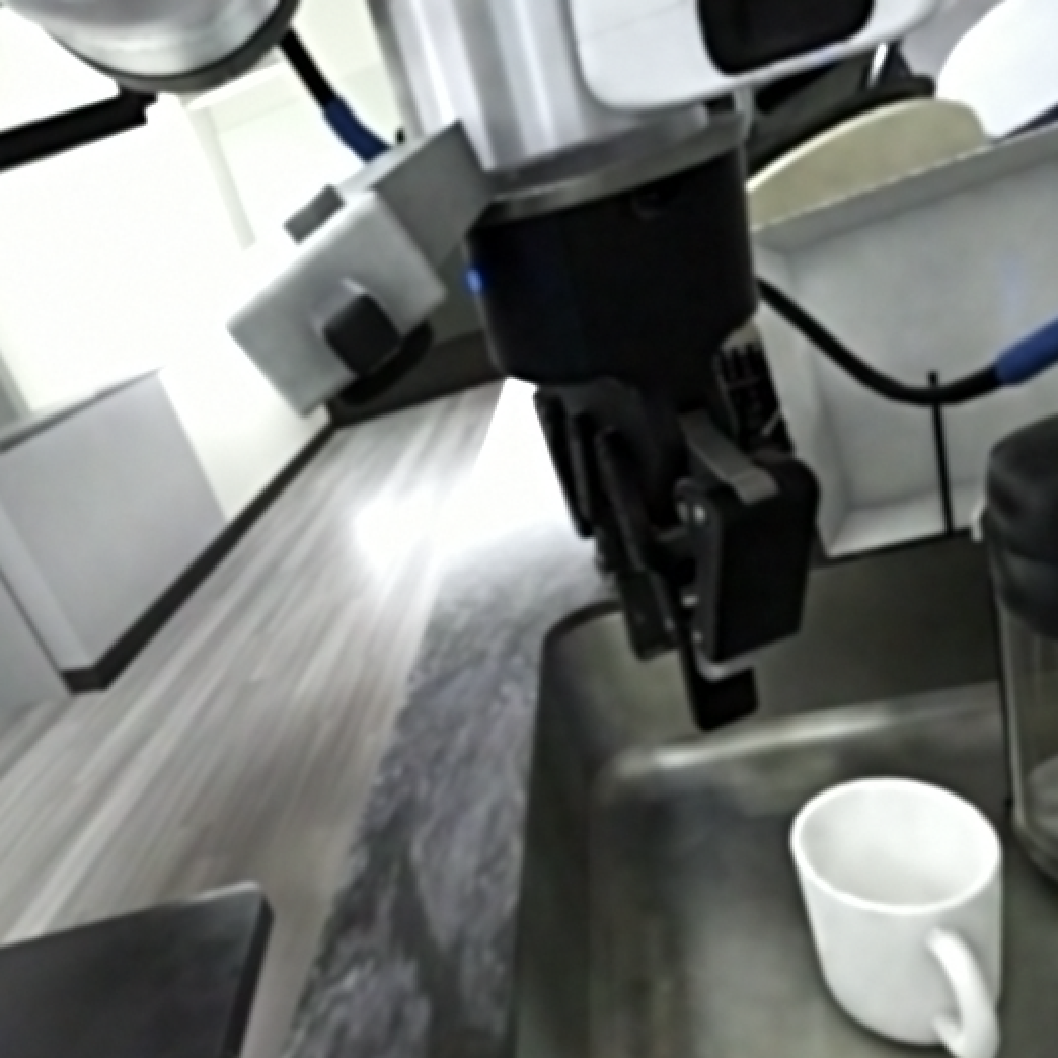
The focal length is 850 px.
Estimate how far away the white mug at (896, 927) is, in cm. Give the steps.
Actual size ≈ 11.4 cm
Edges: (896, 780), (896, 1039)
Size in pixels = 1039 − 780 = 259 px
Distance = focal length × actual size ÷ size in pixels = 850 × 11.4 ÷ 259 = 37.4 cm
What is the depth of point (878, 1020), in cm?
38.5
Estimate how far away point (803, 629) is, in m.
0.534
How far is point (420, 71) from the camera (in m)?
0.196
